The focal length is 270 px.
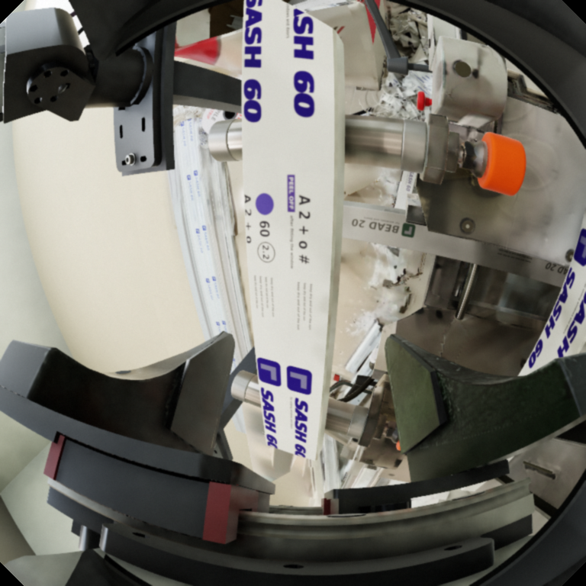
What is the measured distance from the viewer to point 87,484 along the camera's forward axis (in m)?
0.024

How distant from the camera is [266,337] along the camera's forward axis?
0.633 ft

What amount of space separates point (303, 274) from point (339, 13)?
0.632 meters

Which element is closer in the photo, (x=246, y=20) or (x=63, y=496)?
(x=63, y=496)

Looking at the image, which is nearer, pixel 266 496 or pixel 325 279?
pixel 266 496

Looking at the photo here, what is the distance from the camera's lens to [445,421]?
0.240 ft

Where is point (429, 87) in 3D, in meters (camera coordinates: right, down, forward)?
(0.485, -0.732, 0.697)

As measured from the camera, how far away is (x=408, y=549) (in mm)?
22

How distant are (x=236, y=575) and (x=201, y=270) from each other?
1.589 metres

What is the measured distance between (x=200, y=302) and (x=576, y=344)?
68.07 inches

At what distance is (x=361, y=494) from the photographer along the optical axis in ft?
0.198

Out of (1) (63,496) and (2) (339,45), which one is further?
(2) (339,45)

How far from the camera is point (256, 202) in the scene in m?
0.154

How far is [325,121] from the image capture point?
120mm

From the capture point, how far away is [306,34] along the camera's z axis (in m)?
0.100

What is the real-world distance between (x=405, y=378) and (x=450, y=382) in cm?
3.8

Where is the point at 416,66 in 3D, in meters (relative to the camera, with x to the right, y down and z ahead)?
(0.147, -0.268, 0.223)
